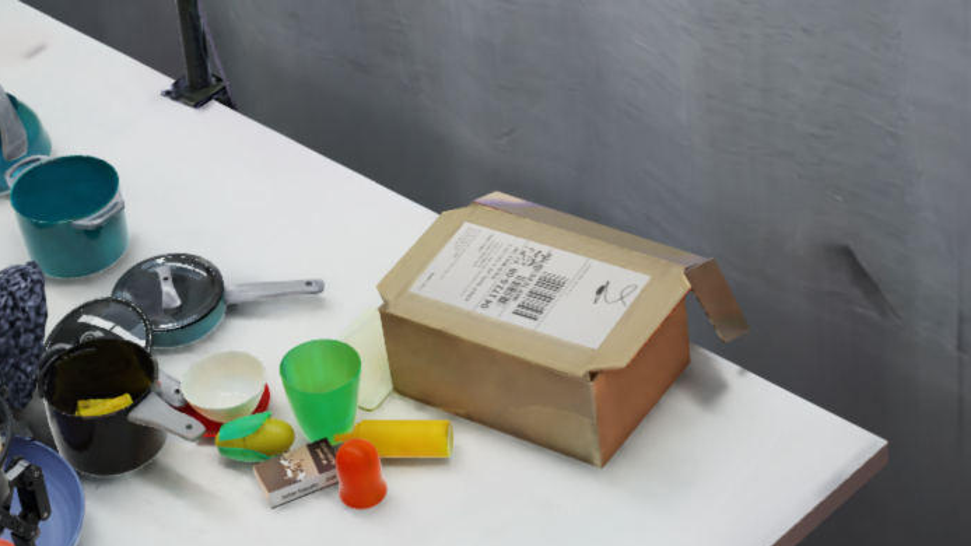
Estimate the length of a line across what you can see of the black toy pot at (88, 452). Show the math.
Physical size ≈ 13.6 cm
Edge pixels: (84, 339), (143, 465)
Size in pixels = √((143 − 84)² + (465 − 339)²) = 139 px
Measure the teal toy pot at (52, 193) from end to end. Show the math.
Physical size ≈ 11.2 cm
Edge pixels: (18, 226), (123, 200)
Size in pixels = √((123 − 18)² + (226 − 200)²) = 108 px
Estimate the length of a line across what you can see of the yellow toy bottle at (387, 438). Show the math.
Physical size ≈ 11.2 cm
Edge pixels: (334, 438), (452, 438)
Size in pixels = 452 − 334 = 118 px
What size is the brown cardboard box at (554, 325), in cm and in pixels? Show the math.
Physical size ≈ 29.0 cm
Edge pixels: (393, 267), (682, 372)
Size in pixels = √((682 − 393)² + (372 − 267)²) = 307 px
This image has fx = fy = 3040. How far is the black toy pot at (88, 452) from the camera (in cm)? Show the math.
Depth = focal length × physical size ÷ size in pixels = 3040 × 13.6 ÷ 139 = 297.4 cm
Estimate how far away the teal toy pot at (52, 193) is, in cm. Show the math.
Depth = focal length × physical size ÷ size in pixels = 3040 × 11.2 ÷ 108 = 315.3 cm
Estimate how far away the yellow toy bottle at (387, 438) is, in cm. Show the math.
Depth = focal length × physical size ÷ size in pixels = 3040 × 11.2 ÷ 118 = 288.5 cm
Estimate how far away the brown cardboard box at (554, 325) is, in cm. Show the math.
Depth = focal length × physical size ÷ size in pixels = 3040 × 29.0 ÷ 307 = 287.2 cm
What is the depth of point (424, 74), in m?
3.434
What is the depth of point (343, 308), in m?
3.014
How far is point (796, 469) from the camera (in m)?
2.767
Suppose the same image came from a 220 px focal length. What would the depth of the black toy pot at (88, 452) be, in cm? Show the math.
Depth = focal length × physical size ÷ size in pixels = 220 × 13.6 ÷ 139 = 21.5 cm
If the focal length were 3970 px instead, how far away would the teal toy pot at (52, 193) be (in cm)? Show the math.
Depth = focal length × physical size ÷ size in pixels = 3970 × 11.2 ÷ 108 = 411.7 cm
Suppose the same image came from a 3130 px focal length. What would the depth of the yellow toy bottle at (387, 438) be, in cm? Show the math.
Depth = focal length × physical size ÷ size in pixels = 3130 × 11.2 ÷ 118 = 297.1 cm
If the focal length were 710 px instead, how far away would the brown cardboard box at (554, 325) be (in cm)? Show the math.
Depth = focal length × physical size ÷ size in pixels = 710 × 29.0 ÷ 307 = 67.1 cm
